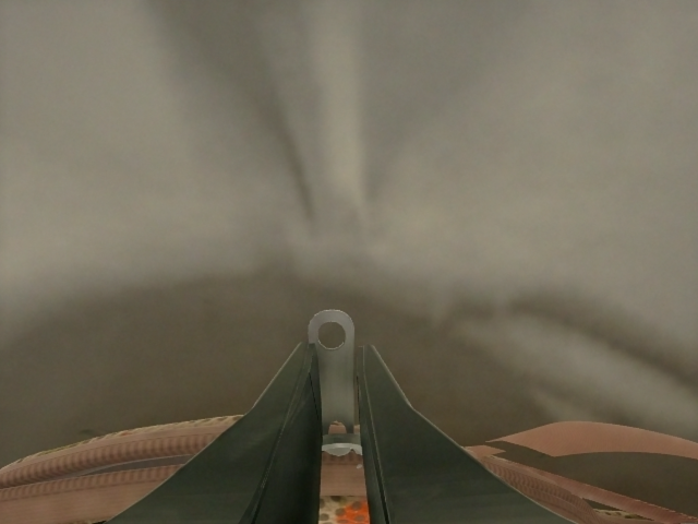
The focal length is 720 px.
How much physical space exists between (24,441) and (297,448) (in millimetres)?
150

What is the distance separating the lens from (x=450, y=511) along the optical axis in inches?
2.58

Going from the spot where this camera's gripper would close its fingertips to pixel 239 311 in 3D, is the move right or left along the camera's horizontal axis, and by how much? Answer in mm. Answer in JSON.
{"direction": "left", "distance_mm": 24}

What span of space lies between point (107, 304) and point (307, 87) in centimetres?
7.8

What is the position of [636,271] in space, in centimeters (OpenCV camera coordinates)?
(6.9, 0.2, 17.2)

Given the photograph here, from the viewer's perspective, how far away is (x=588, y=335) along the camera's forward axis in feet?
0.625

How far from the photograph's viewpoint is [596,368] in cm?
20.2

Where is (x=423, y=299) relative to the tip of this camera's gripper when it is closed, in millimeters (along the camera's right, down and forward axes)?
(22, -7, 41)

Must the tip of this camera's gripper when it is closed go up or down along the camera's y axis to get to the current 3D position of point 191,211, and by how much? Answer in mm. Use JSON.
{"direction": "up", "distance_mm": 27}

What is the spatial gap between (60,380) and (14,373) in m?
0.012

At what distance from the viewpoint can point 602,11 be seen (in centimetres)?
12.2

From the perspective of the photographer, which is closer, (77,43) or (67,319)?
(77,43)

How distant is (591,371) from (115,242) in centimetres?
13.3

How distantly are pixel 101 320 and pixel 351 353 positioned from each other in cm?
7.1

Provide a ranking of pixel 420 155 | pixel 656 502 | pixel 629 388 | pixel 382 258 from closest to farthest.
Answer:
pixel 420 155
pixel 382 258
pixel 629 388
pixel 656 502

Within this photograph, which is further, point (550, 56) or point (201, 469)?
point (550, 56)

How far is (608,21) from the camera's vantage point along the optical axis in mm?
124

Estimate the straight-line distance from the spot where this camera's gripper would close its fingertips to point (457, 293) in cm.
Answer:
5.0

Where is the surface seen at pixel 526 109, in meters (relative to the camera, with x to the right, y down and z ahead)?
(0.034, -0.029, 0.137)

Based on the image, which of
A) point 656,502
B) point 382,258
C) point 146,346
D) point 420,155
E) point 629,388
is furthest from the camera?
point 656,502

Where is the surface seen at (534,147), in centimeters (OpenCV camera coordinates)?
(3.7, -2.3, 14.3)

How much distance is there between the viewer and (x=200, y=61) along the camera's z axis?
12.6cm

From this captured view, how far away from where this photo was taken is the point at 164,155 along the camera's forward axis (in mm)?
141

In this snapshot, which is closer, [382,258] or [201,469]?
[201,469]

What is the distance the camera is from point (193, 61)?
0.126m

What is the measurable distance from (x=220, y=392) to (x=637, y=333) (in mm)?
115

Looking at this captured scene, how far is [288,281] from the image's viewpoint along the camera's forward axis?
169mm
